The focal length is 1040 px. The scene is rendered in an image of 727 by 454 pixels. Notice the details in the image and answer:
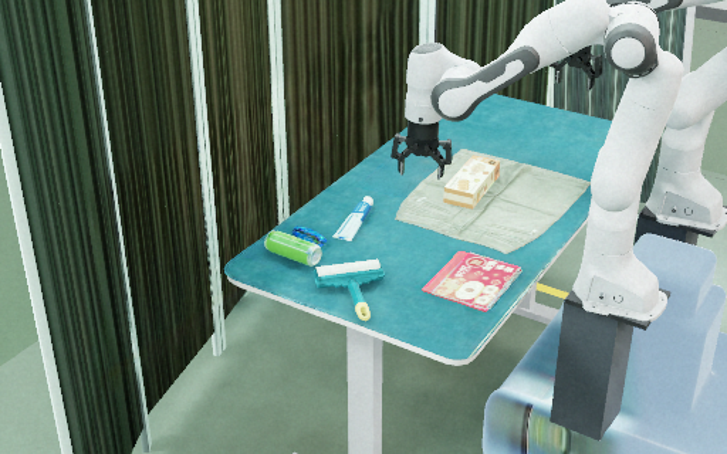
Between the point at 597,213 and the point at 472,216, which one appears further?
the point at 472,216

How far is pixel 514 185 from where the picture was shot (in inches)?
119.37

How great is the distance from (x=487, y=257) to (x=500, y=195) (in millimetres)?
350

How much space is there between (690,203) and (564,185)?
0.378 m

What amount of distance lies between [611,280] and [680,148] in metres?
0.525

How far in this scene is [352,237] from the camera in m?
2.779

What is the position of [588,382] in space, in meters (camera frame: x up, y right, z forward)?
(-0.391, 0.566, 2.609)

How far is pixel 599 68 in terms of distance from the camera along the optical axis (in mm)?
2844

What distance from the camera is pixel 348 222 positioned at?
111.23 inches

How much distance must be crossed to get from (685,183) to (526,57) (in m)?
0.819

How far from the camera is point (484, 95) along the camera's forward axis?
2270 mm

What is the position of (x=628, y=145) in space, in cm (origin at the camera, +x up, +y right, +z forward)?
(17.9, 58.1, 227.5)

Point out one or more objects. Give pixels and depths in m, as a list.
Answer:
- lint roller (375, 273): 2.581 m
- green drink can (273, 237): 2.686 m
- orange snack box (463, 195): 2.899 m
- red desk calendar (457, 281): 2.586 m
- grey cloth (507, 226): 2.829 m

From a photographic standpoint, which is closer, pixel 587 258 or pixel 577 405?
pixel 587 258

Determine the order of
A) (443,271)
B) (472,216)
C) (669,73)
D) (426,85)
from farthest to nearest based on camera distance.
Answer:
(472,216) > (443,271) > (426,85) > (669,73)

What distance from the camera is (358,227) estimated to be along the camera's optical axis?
9.225 ft

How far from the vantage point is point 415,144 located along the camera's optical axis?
248.6cm

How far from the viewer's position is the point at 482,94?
2.269 meters
